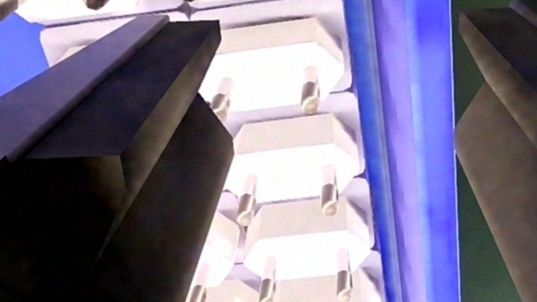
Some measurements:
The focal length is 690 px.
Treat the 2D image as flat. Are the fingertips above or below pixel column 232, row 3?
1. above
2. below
2. below
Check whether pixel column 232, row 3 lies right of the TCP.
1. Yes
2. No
2. No
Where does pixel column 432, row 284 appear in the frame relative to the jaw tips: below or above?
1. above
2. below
2. below
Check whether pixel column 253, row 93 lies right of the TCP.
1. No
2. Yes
1. No
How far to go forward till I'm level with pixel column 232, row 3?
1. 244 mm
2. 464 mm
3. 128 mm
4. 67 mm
4. 67 mm
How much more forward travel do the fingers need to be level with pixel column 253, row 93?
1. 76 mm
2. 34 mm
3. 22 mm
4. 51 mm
4. 51 mm
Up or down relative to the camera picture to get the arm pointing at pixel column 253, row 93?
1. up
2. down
2. down
